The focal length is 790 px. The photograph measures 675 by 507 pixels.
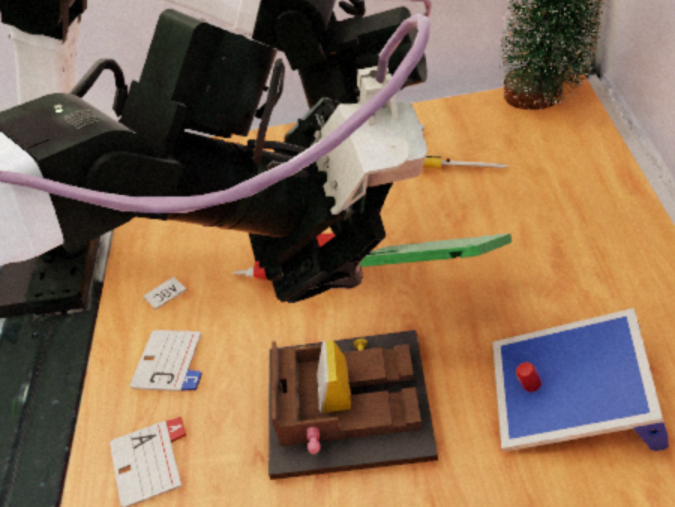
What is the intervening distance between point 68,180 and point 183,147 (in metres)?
0.09

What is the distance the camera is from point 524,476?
0.73 meters

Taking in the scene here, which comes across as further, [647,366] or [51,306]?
[51,306]

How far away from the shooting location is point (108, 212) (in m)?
0.42

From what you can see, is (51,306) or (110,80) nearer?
(51,306)

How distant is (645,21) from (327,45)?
528 mm

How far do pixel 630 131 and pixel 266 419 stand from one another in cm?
66.6

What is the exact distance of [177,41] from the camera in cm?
44.8

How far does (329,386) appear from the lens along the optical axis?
0.75 meters

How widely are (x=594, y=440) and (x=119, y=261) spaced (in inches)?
24.70

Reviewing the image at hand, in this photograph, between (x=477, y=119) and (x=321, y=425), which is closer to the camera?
(x=321, y=425)

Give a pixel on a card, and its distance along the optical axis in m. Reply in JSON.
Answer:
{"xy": [155, 450], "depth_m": 0.799}

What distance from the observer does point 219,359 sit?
886mm

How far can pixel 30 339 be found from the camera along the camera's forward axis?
949mm

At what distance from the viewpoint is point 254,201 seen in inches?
19.93

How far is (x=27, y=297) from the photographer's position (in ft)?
3.16

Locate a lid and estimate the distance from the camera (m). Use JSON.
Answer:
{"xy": [608, 380], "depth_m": 0.748}

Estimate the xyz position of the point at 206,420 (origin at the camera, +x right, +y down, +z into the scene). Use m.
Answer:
(-0.139, 0.177, 0.824)

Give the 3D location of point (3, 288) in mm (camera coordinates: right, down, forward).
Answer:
(-427, 45, 994)
